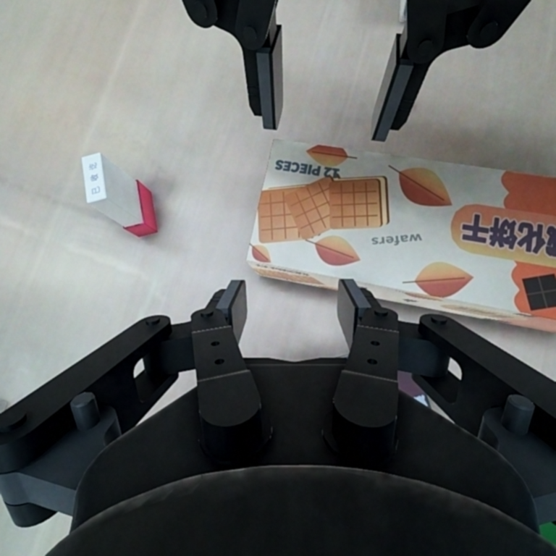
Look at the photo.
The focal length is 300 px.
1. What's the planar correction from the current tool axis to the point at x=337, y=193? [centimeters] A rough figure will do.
Right by 3 cm, then up by 5 cm.
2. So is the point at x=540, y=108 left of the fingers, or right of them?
Right.
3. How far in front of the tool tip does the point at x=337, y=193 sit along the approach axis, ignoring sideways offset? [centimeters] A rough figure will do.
6 cm.
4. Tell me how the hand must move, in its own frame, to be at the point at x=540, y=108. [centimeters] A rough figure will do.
Right by 20 cm, then up by 11 cm, then forward by 14 cm.
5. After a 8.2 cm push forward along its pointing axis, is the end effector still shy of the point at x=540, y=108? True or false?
True.
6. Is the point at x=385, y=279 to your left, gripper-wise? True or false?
False.
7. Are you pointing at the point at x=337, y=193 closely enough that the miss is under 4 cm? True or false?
False.
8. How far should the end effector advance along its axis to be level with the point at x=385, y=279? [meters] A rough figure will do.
0.03 m.
